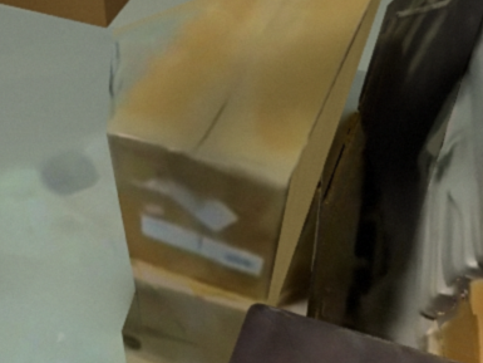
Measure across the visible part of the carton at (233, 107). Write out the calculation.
Real size ≈ 31.3 cm
Endpoints: (110, 65), (332, 142)
Size in pixels = √((332 - 110)² + (142 - 65)²) = 235 px
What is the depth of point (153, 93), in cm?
74.3
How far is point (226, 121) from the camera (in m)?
0.706
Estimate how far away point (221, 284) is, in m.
0.828
